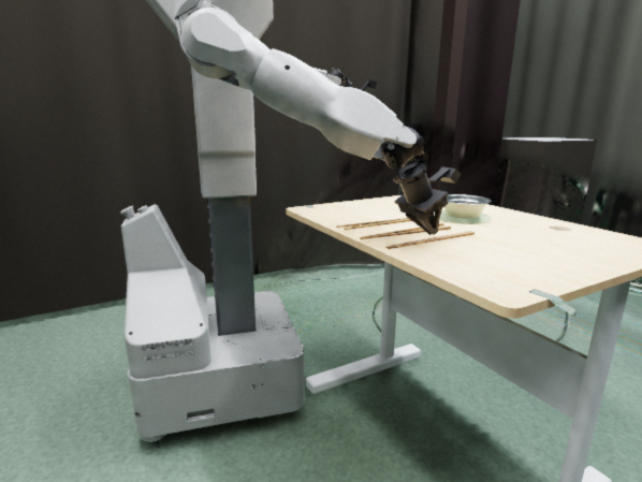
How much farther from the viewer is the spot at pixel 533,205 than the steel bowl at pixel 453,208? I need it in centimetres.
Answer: about 111 centimeters
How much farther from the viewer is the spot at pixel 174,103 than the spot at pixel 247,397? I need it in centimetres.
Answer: about 75 centimeters
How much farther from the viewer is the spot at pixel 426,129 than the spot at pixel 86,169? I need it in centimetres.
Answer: about 71 centimeters
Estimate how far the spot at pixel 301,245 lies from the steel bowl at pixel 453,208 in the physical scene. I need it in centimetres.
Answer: about 144 centimeters
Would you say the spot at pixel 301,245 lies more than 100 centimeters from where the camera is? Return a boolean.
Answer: true
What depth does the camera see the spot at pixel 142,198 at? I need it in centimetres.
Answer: about 199 centimeters
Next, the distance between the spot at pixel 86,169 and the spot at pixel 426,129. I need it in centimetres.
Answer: about 187 centimeters
